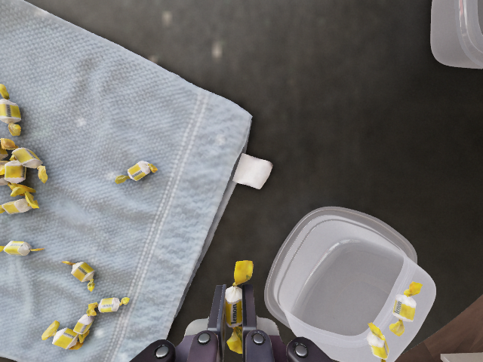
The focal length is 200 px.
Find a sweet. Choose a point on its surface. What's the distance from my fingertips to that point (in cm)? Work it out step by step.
Where the fingertips would meet: at (234, 297), depth ~ 13.8 cm
Sweet: at (247, 268), depth ~ 12.9 cm
Forward = object depth - fingertip depth = 12.9 - 13.8 = -0.9 cm
Right of the fingertips ~ 0.8 cm
Down from the fingertips ~ -2.4 cm
Distance = sqrt(forward**2 + right**2 + down**2) = sqrt((-0.9)**2 + 0.8**2 + (-2.4)**2) = 2.7 cm
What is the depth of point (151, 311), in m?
0.255
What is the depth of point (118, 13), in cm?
22.0
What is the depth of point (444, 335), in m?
1.120
